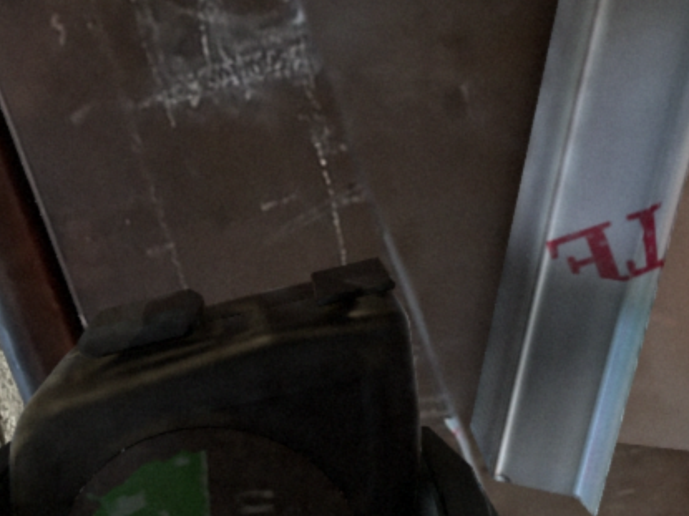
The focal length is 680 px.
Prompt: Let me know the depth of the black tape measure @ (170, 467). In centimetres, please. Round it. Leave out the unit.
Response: 11

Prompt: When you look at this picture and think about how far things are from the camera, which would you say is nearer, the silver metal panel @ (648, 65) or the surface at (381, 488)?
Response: surface at (381, 488)

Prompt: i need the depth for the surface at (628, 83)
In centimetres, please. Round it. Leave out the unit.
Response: 20

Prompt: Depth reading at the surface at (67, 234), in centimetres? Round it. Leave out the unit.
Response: 24

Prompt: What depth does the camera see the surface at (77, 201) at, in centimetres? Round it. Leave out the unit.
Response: 24

